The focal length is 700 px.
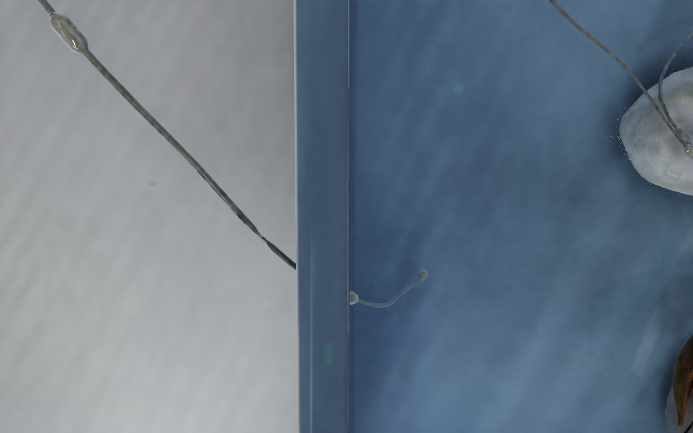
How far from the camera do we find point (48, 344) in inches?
6.51

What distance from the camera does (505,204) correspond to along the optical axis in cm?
16.5

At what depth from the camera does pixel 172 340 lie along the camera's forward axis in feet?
0.55

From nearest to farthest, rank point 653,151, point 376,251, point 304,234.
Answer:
point 304,234 < point 653,151 < point 376,251

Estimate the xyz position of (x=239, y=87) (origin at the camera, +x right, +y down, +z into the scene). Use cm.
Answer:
(-2.4, -2.9, 15.9)

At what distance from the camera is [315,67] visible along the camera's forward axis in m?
0.07

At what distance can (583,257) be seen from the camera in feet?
0.55

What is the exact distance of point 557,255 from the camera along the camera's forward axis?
16.8cm

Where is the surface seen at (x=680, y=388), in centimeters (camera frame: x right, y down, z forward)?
(7.3, 3.7, 15.2)

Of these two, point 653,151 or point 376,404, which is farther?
point 376,404

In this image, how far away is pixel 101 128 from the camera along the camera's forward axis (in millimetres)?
158

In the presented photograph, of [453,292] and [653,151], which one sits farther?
[453,292]

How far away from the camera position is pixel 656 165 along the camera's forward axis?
5.70 inches

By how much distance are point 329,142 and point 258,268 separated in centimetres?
9.4

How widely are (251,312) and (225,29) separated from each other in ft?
0.22

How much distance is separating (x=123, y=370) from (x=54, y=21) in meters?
0.12

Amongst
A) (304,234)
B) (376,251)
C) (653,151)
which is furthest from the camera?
(376,251)

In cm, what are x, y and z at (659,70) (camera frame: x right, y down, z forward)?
(7.3, -3.4, 16.3)

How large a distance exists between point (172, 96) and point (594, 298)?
0.364 feet

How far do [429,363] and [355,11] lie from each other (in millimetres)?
85

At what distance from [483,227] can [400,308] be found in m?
0.03

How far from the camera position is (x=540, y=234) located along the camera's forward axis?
0.549 ft

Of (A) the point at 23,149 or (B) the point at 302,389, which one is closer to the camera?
(B) the point at 302,389
